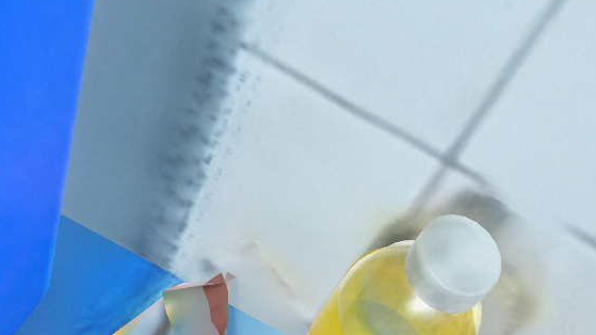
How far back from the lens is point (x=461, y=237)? 333 millimetres.
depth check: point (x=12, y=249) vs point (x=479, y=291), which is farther Point (x=12, y=249).
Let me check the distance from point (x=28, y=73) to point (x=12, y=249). 111 millimetres.
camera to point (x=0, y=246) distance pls 357 millimetres.
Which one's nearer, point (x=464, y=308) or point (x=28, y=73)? Point (x=28, y=73).
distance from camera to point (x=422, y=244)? 327 millimetres.
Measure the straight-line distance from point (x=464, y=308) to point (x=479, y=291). 12 millimetres.
